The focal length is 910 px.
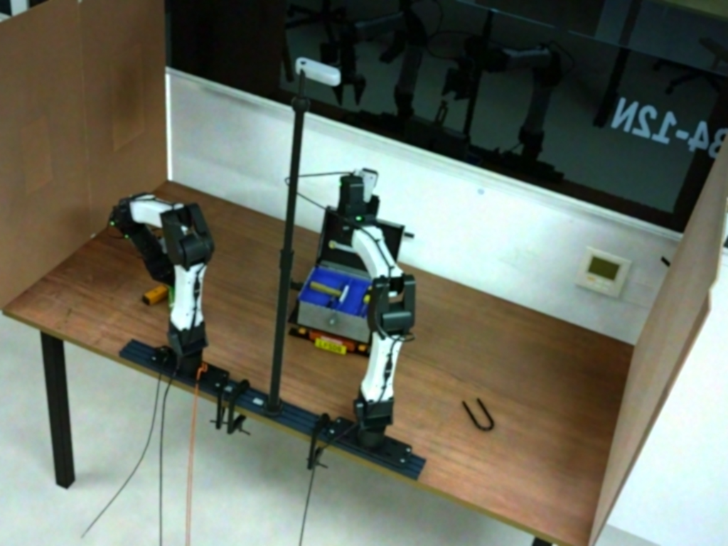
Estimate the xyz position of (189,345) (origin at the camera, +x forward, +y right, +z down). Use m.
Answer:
(2.252, -0.433, 0.181)

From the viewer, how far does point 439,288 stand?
9.032 feet

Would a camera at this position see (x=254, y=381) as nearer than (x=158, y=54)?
Yes

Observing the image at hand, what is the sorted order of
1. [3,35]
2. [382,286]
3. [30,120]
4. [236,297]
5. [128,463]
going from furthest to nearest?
[128,463] > [236,297] > [30,120] > [3,35] > [382,286]

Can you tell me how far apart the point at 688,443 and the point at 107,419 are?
75.53 inches

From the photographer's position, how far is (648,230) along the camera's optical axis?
245.8 cm

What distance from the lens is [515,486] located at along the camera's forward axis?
7.139 ft

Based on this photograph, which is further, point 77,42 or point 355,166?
point 355,166

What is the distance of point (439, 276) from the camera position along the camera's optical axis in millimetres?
2802

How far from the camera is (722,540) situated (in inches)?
115.37

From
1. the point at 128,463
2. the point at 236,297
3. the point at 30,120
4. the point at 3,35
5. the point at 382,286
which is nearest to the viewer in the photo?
the point at 382,286

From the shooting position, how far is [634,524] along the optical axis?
3.040 metres

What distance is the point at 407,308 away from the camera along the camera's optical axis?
1.958 m

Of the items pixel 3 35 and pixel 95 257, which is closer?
pixel 3 35

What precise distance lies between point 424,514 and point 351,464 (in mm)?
308

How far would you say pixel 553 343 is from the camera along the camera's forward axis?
8.608ft

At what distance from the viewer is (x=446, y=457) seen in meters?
2.219

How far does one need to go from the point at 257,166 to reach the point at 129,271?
1.745ft

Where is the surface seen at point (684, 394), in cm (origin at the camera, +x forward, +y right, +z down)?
(269.3, 95.0, 36.2)

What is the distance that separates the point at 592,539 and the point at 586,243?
2.833 ft

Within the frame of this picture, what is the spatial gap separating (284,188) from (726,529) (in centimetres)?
178.0

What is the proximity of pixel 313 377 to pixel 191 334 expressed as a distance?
354 millimetres

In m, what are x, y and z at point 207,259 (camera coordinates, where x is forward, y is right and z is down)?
(2.098, -0.361, -0.032)
